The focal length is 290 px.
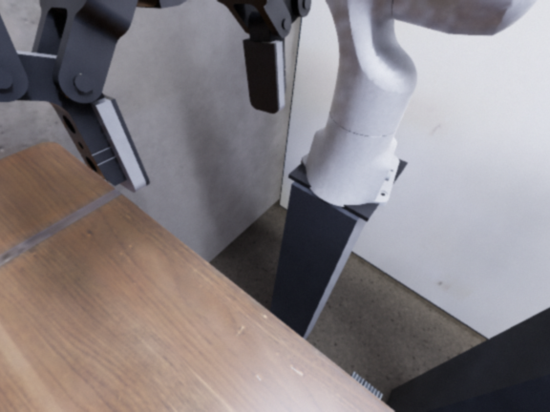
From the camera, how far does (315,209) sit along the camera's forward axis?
1.820 feet

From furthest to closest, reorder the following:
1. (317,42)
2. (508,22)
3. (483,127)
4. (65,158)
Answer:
(317,42), (483,127), (65,158), (508,22)

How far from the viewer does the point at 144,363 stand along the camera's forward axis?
1.091ft

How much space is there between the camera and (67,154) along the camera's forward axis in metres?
0.555

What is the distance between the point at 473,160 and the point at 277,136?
0.764 m

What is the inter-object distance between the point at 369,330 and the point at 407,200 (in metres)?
0.585

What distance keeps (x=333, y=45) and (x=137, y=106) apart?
0.638m

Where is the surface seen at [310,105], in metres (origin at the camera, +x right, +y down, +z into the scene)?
(0.140, -0.391, 1.123)

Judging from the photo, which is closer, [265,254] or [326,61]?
[326,61]

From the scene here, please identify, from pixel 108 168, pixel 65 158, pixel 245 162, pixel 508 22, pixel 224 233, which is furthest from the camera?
pixel 224 233

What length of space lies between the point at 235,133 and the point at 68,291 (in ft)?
2.573

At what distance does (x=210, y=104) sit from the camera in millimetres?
886

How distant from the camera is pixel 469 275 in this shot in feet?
3.580

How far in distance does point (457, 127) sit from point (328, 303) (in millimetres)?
870

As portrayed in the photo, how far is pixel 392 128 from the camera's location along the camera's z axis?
428 mm

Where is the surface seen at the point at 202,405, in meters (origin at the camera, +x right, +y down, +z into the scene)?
(-0.076, 0.213, 0.310)

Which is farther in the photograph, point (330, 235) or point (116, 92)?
point (116, 92)

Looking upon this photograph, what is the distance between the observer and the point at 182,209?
103.3 cm

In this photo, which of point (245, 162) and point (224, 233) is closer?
point (245, 162)

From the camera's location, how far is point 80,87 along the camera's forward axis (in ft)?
0.286

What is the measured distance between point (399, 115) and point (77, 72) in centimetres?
41.6

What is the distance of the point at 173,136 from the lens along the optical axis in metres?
0.832

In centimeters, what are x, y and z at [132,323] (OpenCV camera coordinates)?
(-17.6, 14.5, 36.1)
